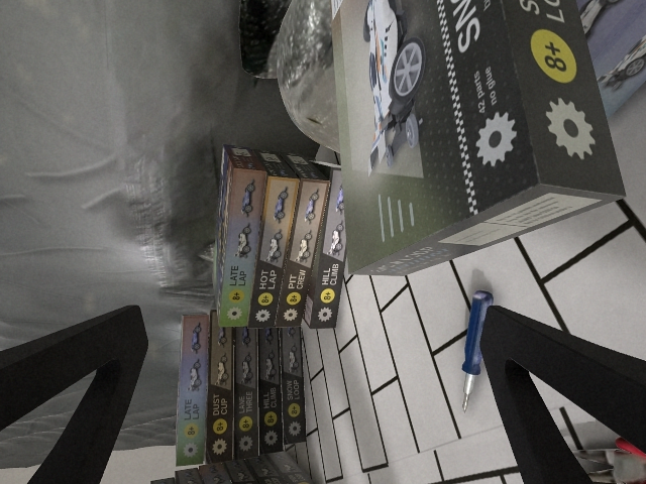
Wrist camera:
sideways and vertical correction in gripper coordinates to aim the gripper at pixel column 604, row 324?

Right by 16.0 centimeters and down by 7.1 centimeters.

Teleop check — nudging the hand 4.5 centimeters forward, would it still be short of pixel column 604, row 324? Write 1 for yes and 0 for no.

1

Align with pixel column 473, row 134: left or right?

Right.

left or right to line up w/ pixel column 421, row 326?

Right.

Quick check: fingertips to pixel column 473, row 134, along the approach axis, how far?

Around 5.8 centimeters.

